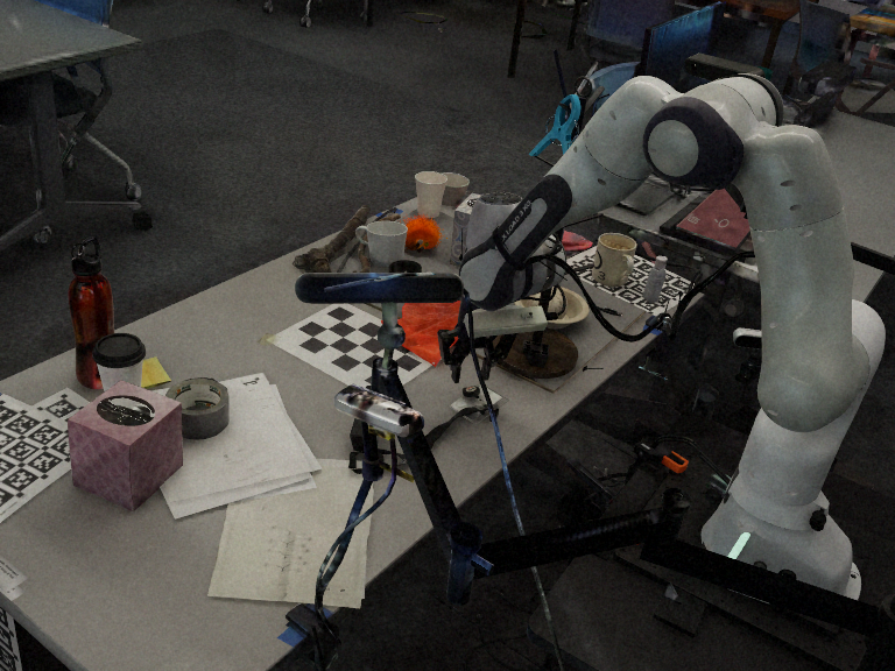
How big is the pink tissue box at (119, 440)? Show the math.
Real size ~ 19.0 cm
Edges: (68, 418), (180, 467)
Apparent size = sqrt((180 - 68)**2 + (467 - 418)**2) = 122 px
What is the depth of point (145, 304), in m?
3.231
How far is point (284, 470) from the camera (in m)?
1.490
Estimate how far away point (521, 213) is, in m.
1.333
